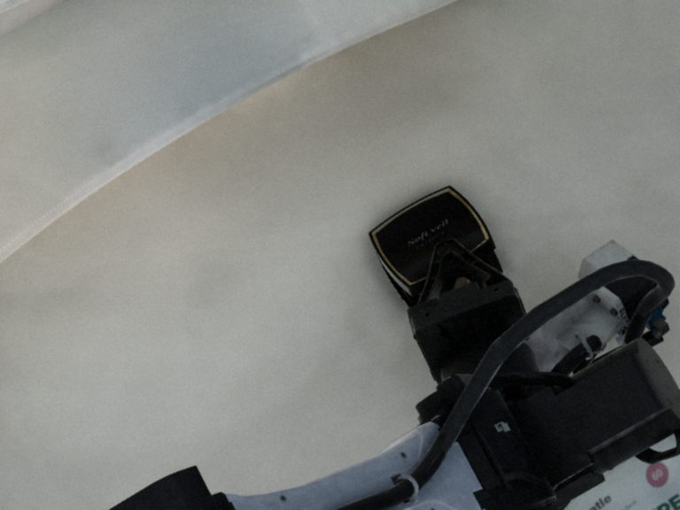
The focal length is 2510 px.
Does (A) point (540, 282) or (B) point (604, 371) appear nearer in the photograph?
(B) point (604, 371)

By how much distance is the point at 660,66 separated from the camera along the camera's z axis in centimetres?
163.4

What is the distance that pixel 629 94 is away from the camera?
5.351ft

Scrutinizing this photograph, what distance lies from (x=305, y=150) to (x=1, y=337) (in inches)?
9.08

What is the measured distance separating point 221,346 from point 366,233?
0.388 feet

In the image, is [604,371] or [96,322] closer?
[604,371]

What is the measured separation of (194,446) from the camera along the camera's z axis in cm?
158.9

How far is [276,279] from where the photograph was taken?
5.289 feet

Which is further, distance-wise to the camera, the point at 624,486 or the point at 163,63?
the point at 624,486

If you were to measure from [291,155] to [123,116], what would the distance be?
137 mm

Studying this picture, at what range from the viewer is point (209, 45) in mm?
1549

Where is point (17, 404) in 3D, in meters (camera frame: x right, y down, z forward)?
(-0.206, 0.095, 1.600)

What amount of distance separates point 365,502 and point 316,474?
33.2cm

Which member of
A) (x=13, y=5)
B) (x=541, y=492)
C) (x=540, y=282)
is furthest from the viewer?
(x=540, y=282)

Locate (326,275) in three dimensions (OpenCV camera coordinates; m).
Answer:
(-0.009, 0.013, 1.611)

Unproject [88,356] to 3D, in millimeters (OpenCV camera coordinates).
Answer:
(-161, 65, 1606)

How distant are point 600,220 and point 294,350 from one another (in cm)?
21.4

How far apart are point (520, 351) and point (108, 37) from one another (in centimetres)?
32.4

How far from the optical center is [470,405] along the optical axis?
132.1 cm

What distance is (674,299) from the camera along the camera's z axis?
1599 mm

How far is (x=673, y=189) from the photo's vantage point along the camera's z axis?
1615mm

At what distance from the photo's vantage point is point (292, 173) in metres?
1.628

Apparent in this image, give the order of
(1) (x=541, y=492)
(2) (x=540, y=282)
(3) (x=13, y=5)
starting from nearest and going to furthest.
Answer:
(1) (x=541, y=492) → (3) (x=13, y=5) → (2) (x=540, y=282)
